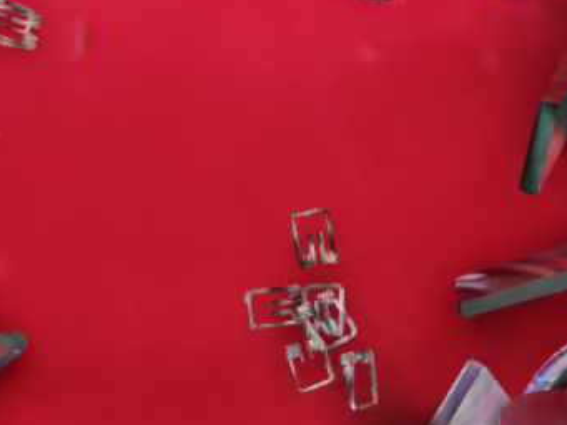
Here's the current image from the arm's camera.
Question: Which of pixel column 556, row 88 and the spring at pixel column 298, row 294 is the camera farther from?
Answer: the spring at pixel column 298, row 294

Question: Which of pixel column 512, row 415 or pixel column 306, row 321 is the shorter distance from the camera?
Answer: pixel column 512, row 415

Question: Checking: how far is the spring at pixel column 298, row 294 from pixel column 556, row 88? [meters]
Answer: 0.088 m

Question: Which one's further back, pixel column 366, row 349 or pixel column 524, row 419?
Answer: pixel column 366, row 349

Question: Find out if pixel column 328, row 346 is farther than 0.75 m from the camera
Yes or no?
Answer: no

